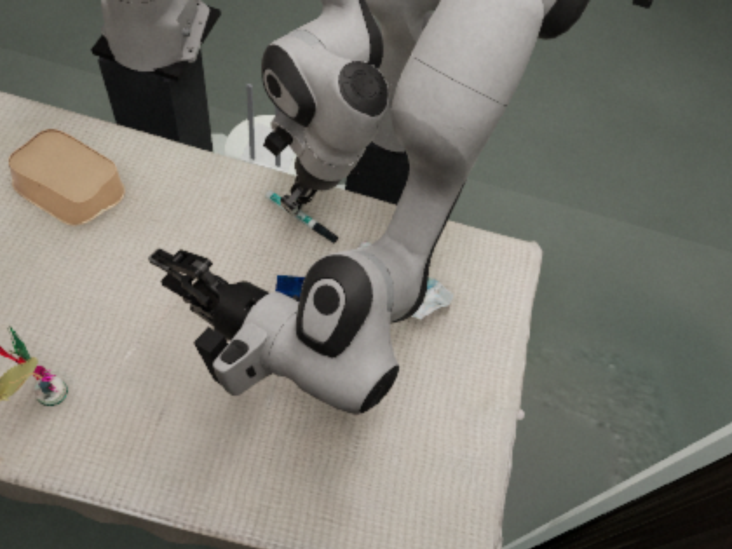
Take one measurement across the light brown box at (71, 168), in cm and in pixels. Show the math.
Actual span ~ 12.5 cm
Edge pixels: (45, 211), (86, 144)
Span in the image = sqrt((86 - 45)**2 + (211 - 144)**2) = 79 px
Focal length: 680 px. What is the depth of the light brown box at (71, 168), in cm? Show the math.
Depth = focal length * actual span / span in the image = 680 * 12.5 / 79 = 107.6 cm
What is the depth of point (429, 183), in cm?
77.3
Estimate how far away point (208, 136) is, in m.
1.586
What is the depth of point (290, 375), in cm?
78.2
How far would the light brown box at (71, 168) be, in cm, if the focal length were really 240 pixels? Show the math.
Depth = focal length * actual span / span in the image = 240 * 12.5 / 79 = 38.0 cm
